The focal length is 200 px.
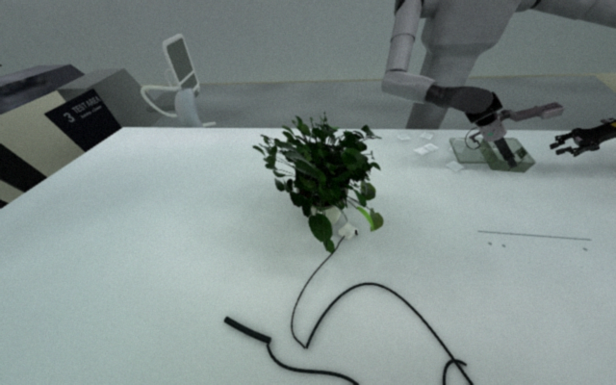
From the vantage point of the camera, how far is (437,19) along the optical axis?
74.4cm

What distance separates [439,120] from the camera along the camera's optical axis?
1.019 metres

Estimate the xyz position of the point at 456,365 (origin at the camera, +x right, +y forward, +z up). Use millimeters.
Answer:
(298, 393, -346)

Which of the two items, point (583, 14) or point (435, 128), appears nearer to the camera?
point (583, 14)

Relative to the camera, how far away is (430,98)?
27.21 inches

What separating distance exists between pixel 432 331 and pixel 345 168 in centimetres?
40.6

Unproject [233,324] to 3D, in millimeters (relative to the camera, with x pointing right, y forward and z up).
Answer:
(-174, 457, -308)

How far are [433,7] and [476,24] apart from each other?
0.169 meters

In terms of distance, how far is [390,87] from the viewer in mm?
770

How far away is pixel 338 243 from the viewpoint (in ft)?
1.883

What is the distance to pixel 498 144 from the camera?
655 mm

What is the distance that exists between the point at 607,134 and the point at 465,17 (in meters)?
0.573

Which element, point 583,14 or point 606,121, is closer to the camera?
point 606,121

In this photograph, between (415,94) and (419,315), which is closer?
(419,315)

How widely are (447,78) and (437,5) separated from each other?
0.902 feet

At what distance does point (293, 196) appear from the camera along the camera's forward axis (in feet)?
1.591

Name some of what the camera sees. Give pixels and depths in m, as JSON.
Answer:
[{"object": "black cable", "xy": [456, 362], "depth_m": 0.394}, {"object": "green plant", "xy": [332, 167], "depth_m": 0.399}]

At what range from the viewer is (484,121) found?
0.613 meters
